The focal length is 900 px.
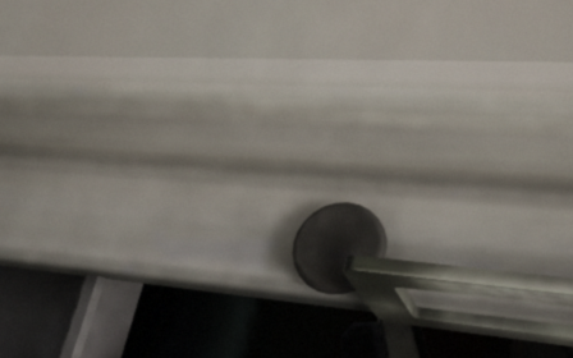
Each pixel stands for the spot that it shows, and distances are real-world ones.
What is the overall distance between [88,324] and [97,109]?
0.037 metres

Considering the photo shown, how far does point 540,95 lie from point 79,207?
8.1 cm

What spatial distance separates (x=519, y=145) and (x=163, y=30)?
0.057m

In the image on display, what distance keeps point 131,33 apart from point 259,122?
0.027 meters

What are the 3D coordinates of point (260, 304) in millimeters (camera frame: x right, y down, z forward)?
(-7, 35, 251)

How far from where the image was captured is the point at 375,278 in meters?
0.116

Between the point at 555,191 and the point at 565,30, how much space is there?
0.024 m

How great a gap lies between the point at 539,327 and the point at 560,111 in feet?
0.099

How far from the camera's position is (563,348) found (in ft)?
0.461

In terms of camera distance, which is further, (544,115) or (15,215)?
(15,215)

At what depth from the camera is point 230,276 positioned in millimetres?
139

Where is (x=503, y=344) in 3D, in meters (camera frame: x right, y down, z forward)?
(0.159, 0.121, 0.662)

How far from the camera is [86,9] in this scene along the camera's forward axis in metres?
0.148

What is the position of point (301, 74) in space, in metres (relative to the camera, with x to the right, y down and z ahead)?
(0.002, -0.015, 0.127)

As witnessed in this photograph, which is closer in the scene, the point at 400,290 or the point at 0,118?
the point at 400,290

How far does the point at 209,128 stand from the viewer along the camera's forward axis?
0.138 meters

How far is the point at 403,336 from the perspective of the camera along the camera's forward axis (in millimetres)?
147

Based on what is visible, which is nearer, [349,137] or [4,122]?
[349,137]

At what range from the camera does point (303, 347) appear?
0.284 meters

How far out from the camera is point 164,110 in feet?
0.446

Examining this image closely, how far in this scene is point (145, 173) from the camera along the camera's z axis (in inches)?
6.04
